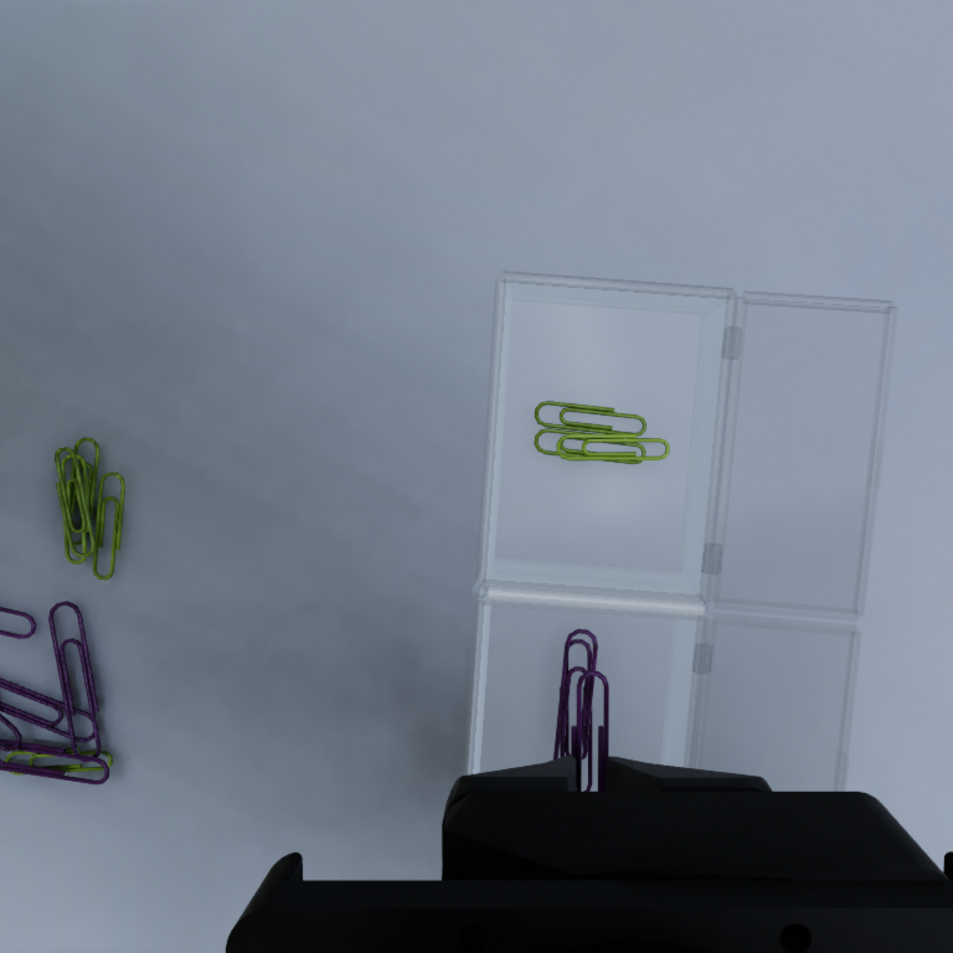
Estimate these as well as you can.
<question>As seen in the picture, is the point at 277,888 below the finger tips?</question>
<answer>yes</answer>
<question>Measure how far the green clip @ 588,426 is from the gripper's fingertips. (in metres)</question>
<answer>0.097 metres</answer>
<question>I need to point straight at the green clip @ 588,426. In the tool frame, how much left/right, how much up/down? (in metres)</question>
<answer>0.001 metres to the right, then 0.093 metres up</answer>
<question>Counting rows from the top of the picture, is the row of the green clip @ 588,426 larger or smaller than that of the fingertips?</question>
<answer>smaller</answer>
